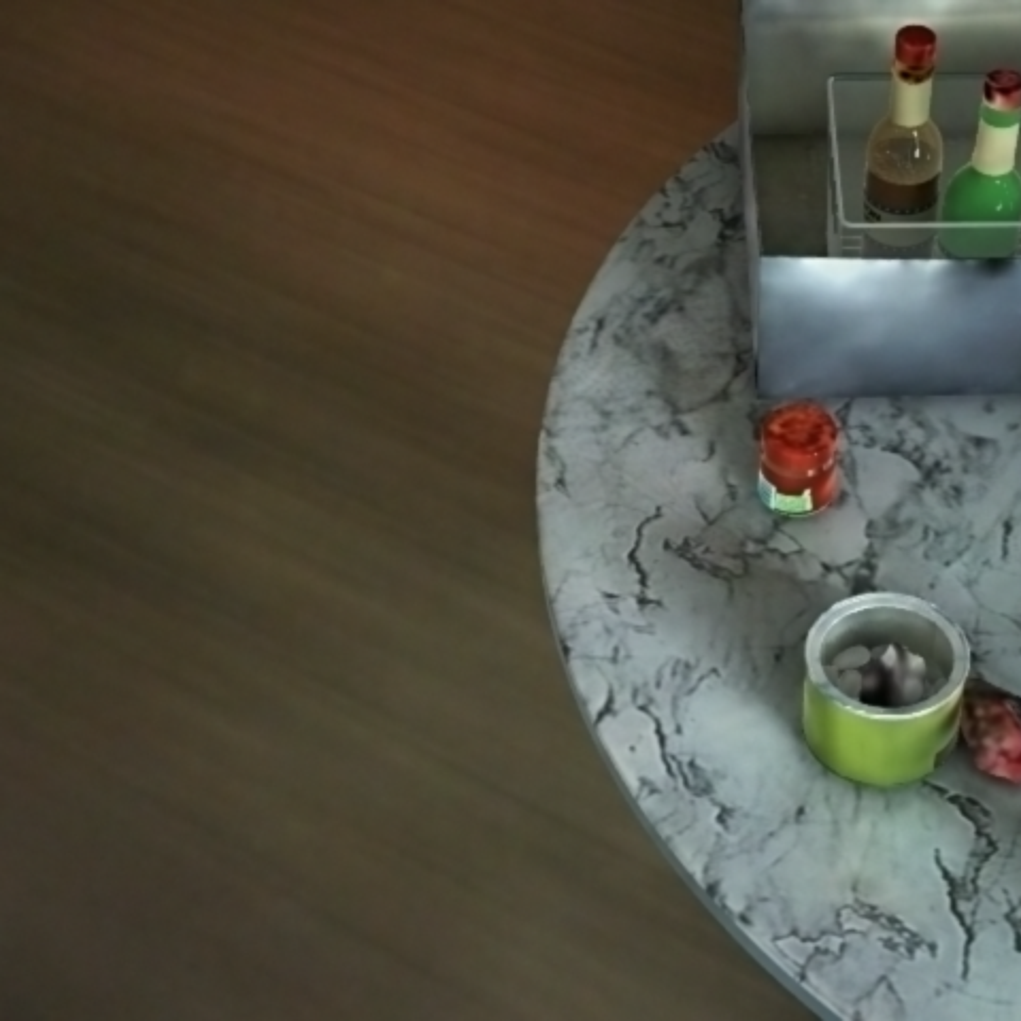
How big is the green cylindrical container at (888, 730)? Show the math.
Physical span ≈ 10.4 cm
Edge pixels: (882, 786), (889, 591)
Span in the image = √((889 − 882)² + (786 − 591)²) = 195 px
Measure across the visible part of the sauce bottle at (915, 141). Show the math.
Physical span ≈ 4.5 cm
Edge pixels: (869, 138), (942, 144)
Span in the image = √((942 − 869)² + (144 − 138)²) = 73 px
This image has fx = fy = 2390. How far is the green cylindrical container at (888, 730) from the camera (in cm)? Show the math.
Depth = focal length × physical span ÷ span in the image = 2390 × 10.4 ÷ 195 = 127.5 cm
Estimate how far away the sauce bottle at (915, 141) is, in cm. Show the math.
Depth = focal length × physical span ÷ span in the image = 2390 × 4.5 ÷ 73 = 147.3 cm
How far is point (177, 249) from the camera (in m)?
2.725
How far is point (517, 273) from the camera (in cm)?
269.5
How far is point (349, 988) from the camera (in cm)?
205.0
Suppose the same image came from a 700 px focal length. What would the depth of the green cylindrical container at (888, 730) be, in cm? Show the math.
Depth = focal length × physical span ÷ span in the image = 700 × 10.4 ÷ 195 = 37.3 cm
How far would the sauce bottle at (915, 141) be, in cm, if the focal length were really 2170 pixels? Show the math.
Depth = focal length × physical span ÷ span in the image = 2170 × 4.5 ÷ 73 = 133.8 cm
